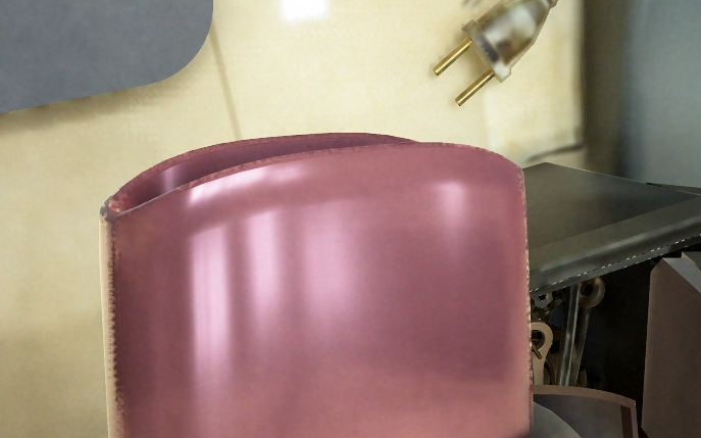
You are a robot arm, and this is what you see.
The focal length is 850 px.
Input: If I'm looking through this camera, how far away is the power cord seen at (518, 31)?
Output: Depth: 38.2 cm.
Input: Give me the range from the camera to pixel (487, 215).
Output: I'd say 7.1 cm.
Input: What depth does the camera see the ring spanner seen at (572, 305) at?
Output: Depth: 42.5 cm.
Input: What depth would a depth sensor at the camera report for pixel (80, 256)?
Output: 35.5 cm.
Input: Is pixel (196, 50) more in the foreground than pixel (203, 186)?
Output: no
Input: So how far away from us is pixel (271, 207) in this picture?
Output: The camera is 6.2 cm from pixel (271, 207).
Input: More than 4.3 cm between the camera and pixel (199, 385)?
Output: yes
